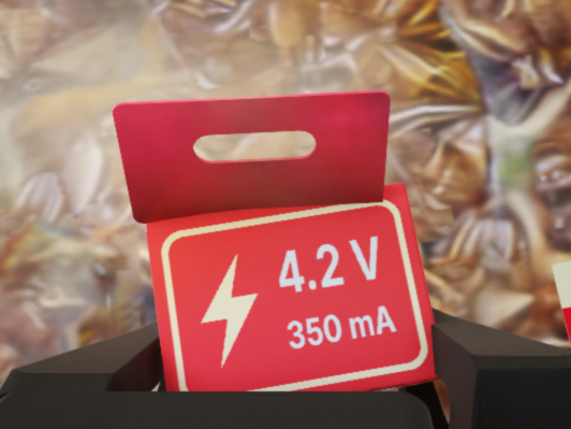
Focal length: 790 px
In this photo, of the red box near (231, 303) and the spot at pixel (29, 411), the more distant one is the red box near (231, 303).
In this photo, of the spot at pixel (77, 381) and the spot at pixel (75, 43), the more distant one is the spot at pixel (75, 43).
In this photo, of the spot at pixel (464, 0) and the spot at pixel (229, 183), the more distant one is the spot at pixel (464, 0).
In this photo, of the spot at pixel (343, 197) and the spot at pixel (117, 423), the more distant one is the spot at pixel (343, 197).
